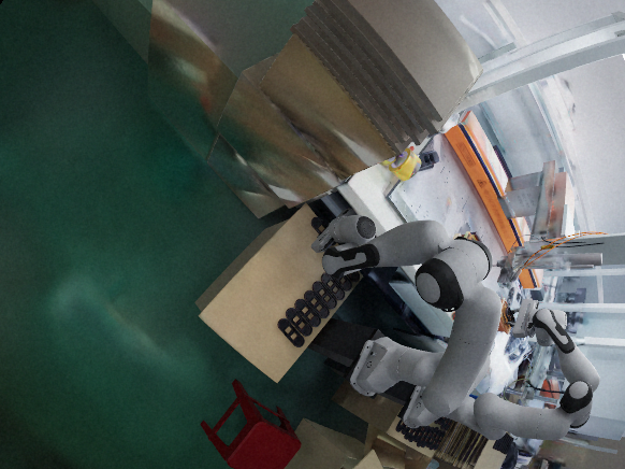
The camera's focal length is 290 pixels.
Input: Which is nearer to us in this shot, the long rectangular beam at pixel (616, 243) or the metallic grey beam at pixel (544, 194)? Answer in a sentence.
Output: Of the two, the long rectangular beam at pixel (616, 243) and the metallic grey beam at pixel (544, 194), the one nearest the camera is the long rectangular beam.
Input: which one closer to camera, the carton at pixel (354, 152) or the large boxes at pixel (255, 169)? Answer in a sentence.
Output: For the carton at pixel (354, 152) versus the large boxes at pixel (255, 169), closer to the camera is the carton.
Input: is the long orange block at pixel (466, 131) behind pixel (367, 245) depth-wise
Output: yes
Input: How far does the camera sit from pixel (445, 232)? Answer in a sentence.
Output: The depth of pixel (445, 232) is 61.6 centimeters.
